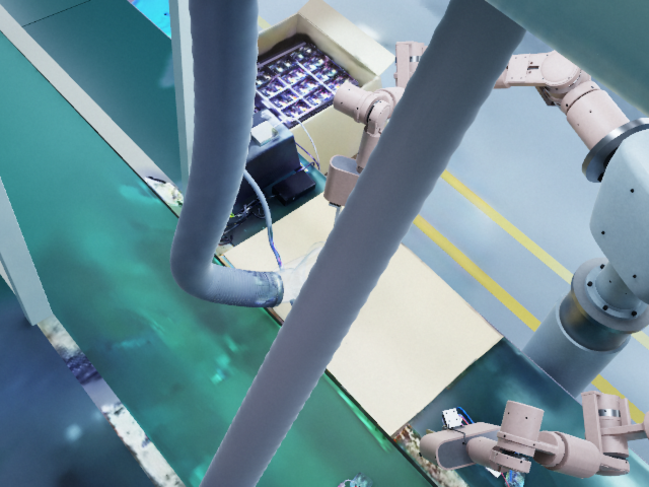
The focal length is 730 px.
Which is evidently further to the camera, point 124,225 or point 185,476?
point 124,225

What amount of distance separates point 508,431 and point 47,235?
117.6cm

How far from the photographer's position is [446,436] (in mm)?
1333

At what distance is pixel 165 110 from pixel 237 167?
1.11m

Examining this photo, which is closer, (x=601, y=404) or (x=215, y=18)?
(x=215, y=18)

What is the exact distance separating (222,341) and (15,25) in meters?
1.21

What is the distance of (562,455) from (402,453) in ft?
1.42

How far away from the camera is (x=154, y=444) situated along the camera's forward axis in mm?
1506

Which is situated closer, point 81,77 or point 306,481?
point 306,481

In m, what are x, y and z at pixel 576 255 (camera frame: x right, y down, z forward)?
(0.964, 0.045, 2.799)

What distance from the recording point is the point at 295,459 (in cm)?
152.1

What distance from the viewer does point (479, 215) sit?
112.53 inches

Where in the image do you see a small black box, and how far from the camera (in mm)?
(294,186), 1896 mm

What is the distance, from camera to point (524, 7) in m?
0.42

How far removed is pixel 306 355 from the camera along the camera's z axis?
894mm

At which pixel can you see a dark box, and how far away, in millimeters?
(264, 149), 1801 millimeters

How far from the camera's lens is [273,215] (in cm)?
187.0

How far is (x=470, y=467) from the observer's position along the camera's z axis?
5.072 ft

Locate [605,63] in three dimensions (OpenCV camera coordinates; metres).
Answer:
(0.153, -0.098, 0.396)
